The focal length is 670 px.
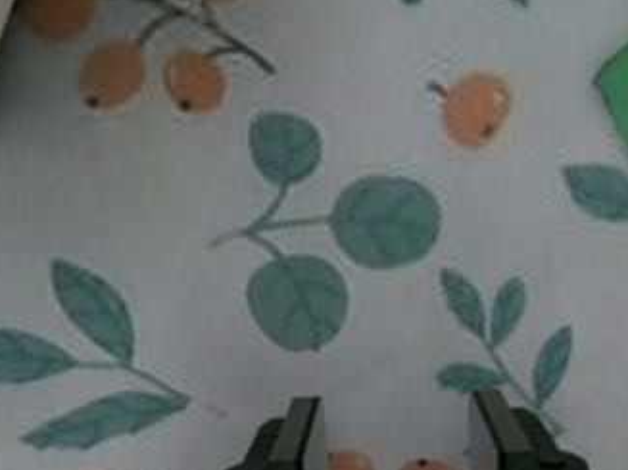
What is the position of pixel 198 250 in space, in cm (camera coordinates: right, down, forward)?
(-3.4, 0.6, 20.7)

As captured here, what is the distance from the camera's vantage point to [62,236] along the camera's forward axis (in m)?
0.202

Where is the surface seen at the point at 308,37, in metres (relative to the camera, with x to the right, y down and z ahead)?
(-0.001, -0.056, 0.214)

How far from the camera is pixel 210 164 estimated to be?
0.209 meters

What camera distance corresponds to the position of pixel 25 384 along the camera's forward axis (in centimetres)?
19.9

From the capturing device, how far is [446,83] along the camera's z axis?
219 mm

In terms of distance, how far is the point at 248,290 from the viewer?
209 mm

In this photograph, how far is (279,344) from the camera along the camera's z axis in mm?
210

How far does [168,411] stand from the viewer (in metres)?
0.204

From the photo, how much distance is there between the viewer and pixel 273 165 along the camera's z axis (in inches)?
8.32

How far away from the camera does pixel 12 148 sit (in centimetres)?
20.1

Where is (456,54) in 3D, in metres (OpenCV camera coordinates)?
(0.045, -0.054, 0.220)
